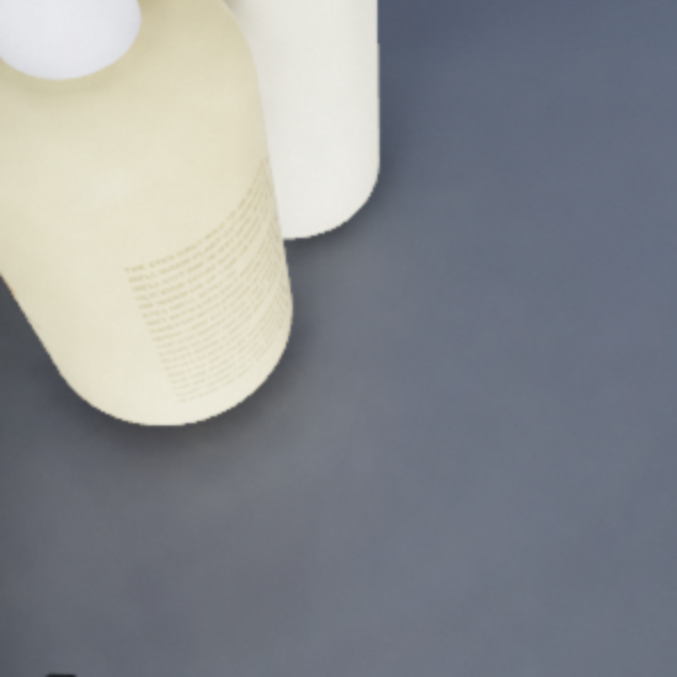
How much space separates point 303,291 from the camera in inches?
13.40

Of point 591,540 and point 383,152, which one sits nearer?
point 591,540

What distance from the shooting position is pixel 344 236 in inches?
13.77

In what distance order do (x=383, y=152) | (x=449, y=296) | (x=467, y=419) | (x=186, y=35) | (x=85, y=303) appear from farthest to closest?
(x=383, y=152) → (x=449, y=296) → (x=467, y=419) → (x=85, y=303) → (x=186, y=35)

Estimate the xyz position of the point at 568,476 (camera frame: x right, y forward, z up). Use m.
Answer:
(0.067, 0.307, -0.040)

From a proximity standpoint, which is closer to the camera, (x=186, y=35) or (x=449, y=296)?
(x=186, y=35)

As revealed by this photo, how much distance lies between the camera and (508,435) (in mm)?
314

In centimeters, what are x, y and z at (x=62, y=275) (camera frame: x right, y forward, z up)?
(-6.0, 23.9, 1.4)

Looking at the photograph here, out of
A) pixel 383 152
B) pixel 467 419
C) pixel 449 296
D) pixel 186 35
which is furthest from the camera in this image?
pixel 383 152

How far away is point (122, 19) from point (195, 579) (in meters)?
0.154

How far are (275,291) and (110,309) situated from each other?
5.3 centimetres

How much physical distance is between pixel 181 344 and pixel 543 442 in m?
0.112

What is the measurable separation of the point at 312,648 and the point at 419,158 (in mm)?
168

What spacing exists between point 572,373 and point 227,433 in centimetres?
10.6

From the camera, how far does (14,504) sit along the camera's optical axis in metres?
0.310

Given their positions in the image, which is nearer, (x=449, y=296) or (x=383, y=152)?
(x=449, y=296)

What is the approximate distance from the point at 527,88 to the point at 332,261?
9.9 centimetres

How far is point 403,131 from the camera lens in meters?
0.370

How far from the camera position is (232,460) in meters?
0.314

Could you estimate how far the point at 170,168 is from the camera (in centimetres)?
21.9

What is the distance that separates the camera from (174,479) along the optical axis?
0.312 meters

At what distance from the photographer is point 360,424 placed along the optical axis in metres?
0.317

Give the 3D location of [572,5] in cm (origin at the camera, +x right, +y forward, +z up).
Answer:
(8.7, 39.5, 12.4)
